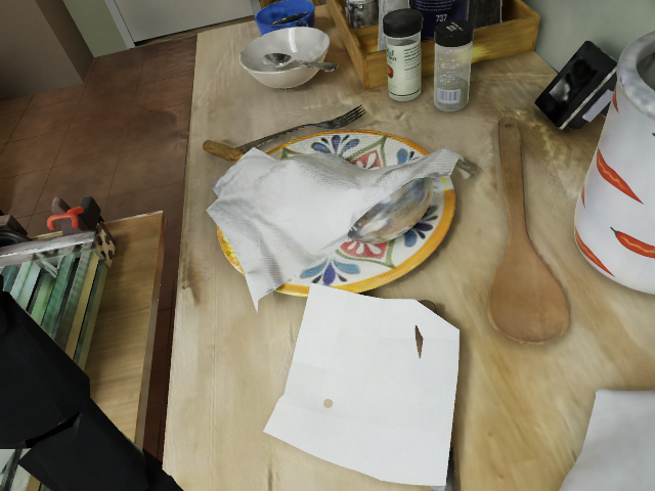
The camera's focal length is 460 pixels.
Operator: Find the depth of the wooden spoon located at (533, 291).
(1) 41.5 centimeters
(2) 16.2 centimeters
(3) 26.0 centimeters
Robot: (1)
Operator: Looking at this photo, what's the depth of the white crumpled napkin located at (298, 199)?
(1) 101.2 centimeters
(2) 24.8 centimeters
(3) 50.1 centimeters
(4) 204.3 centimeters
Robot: (3)
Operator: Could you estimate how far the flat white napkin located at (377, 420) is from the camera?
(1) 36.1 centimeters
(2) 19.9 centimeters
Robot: (1)
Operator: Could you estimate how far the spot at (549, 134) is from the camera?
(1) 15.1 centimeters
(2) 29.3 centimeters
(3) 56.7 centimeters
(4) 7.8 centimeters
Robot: (3)
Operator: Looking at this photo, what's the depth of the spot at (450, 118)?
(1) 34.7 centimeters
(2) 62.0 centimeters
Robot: (2)
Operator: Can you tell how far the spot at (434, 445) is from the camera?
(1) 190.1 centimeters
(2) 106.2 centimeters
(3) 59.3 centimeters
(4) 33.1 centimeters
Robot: (4)
